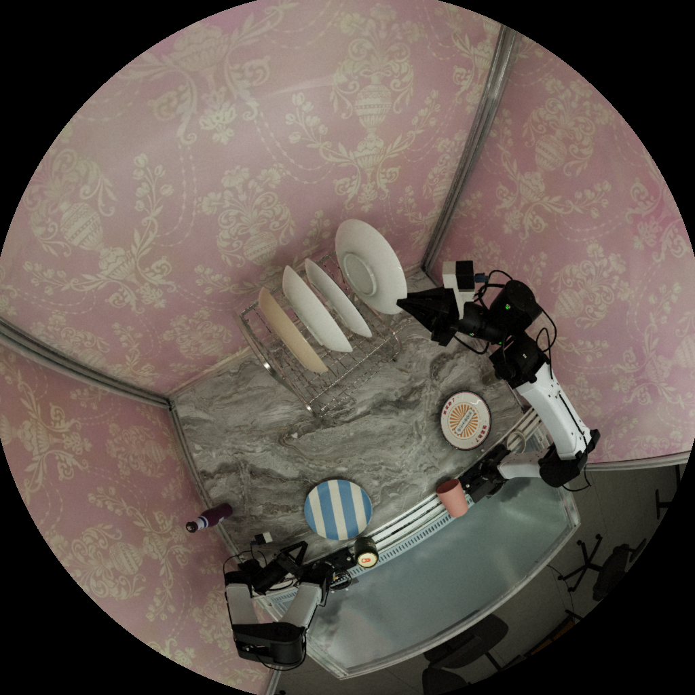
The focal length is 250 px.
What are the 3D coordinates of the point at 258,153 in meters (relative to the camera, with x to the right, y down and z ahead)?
(-0.150, -0.326, 0.308)

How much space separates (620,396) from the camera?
37.1 centimetres

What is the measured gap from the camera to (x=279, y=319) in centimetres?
35.7

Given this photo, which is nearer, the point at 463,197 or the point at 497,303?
the point at 497,303

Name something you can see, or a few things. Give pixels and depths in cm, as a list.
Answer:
- green can (364, 544): 54.0 cm
- silver dish rack (247, 332): 40.0 cm
- white plate (374, 256): 36.9 cm
- blue striped plate (324, 514): 62.4 cm
- purple bottle (211, 514): 50.8 cm

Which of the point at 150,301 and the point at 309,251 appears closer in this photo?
the point at 150,301

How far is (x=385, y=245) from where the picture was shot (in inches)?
13.81

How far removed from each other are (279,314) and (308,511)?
60.4cm

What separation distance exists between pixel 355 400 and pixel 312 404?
13.5 centimetres

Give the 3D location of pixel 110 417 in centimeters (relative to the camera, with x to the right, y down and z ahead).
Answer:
(-66.9, 19.7, 45.2)

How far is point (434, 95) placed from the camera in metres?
0.299

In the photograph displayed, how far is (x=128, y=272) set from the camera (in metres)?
0.336

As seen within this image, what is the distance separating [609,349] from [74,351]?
1.361 metres

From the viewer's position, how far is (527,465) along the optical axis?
16.35 inches

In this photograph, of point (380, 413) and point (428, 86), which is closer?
point (428, 86)

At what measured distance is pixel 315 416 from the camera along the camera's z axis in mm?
628

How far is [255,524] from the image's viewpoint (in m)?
0.609

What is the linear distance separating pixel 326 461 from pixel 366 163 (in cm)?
79.6
